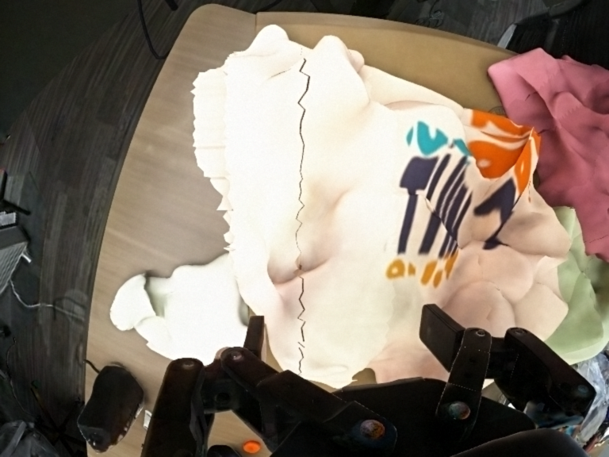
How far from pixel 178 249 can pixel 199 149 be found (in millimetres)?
323

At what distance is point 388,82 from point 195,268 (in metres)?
0.402

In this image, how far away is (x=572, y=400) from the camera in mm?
58

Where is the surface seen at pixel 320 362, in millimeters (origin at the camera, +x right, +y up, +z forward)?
(10, -81, 174)

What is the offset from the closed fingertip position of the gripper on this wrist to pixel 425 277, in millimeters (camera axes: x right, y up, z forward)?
(49, 21, 1)

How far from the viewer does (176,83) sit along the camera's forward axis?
0.436 m

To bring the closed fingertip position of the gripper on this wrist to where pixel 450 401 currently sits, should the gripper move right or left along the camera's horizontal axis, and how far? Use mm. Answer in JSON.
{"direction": "right", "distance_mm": 19}

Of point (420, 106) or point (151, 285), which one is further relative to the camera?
point (151, 285)

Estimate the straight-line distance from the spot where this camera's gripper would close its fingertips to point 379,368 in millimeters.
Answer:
97

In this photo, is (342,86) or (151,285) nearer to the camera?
(342,86)

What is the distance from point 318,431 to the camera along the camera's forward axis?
69 mm

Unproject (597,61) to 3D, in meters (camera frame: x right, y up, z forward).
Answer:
(0.559, 0.318, 0.324)

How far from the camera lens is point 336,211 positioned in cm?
16.8

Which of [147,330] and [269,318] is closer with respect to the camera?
[269,318]

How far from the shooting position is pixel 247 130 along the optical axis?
170 millimetres

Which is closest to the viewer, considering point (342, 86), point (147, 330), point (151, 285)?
point (342, 86)

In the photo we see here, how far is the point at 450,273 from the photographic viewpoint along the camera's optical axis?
185mm

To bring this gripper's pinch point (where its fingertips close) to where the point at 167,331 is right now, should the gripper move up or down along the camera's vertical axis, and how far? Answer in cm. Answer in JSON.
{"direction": "down", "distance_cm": 12.4}

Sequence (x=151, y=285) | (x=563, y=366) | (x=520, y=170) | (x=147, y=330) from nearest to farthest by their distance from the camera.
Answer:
(x=563, y=366) < (x=520, y=170) < (x=151, y=285) < (x=147, y=330)

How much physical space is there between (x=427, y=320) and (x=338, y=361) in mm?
56

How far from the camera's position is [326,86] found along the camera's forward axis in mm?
135

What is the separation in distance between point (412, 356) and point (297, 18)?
10.57 inches

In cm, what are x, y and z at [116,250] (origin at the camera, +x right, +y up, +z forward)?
(-33.4, -3.9, 47.3)

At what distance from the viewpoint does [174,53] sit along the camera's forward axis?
42.7cm

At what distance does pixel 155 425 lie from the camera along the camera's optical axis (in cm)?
6.6

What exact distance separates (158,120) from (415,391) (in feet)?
1.670

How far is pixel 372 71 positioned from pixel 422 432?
211mm
